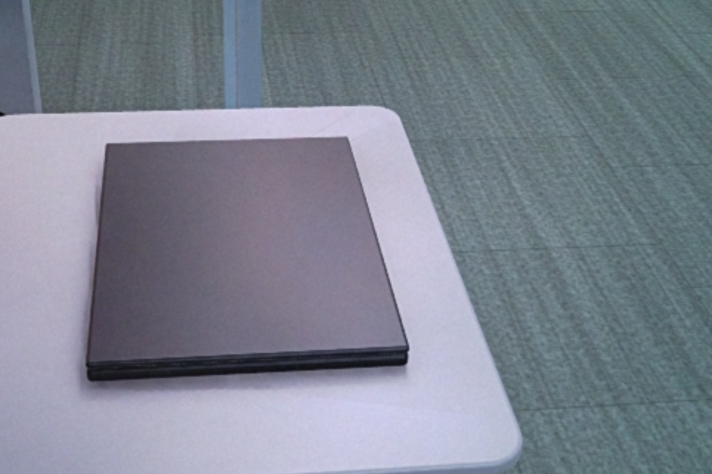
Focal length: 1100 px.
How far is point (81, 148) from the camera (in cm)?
105.4
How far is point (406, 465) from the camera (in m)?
0.714
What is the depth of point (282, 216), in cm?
92.8
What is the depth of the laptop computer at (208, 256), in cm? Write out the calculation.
Actual size ≈ 22.9 cm
Edge pixels: (94, 263), (380, 248)
Size in the image = sqrt((380 - 94)^2 + (263 - 248)^2) = 286 px
Depth = focal length * actual size / size in the image = 1100 * 22.9 / 286 = 88.1 cm
